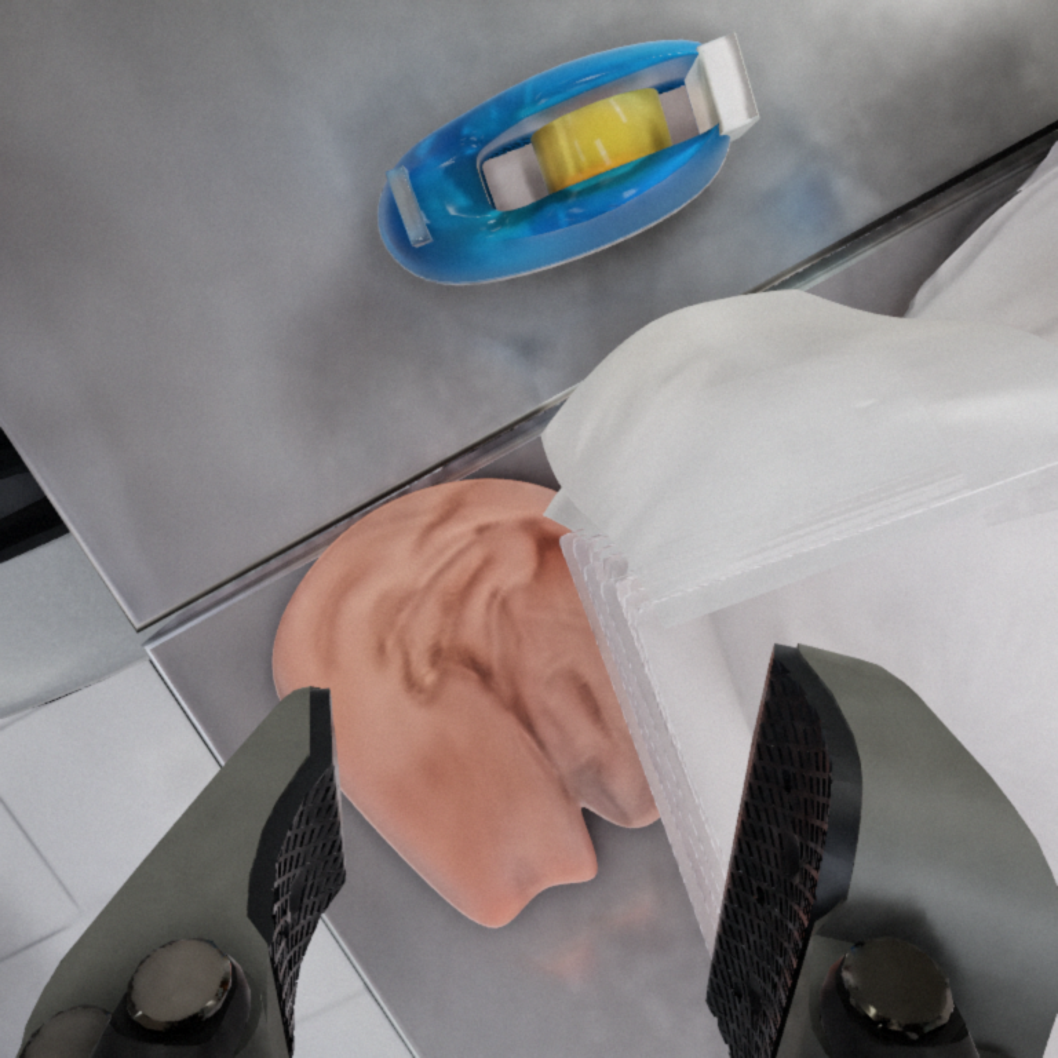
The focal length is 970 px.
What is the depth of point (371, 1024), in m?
1.436
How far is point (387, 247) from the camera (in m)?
0.319
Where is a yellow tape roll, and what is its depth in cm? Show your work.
Pixel: (608, 126)
Opposite edges: (537, 162), (663, 111)
Apparent span = √((663 − 537)² + (162 − 111)²) = 136 px
Real span ≈ 3.8 cm
Distance = focal length × real span / apparent span = 970 × 3.8 / 136 = 27.1 cm
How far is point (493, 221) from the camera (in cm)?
28.7
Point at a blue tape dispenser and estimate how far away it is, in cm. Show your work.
Pixel: (466, 212)
Opposite edges: (380, 237), (752, 88)
Apparent span = √((752 − 380)² + (237 − 88)²) = 401 px
Real span ≈ 11.4 cm
Distance = focal length × real span / apparent span = 970 × 11.4 / 401 = 27.6 cm
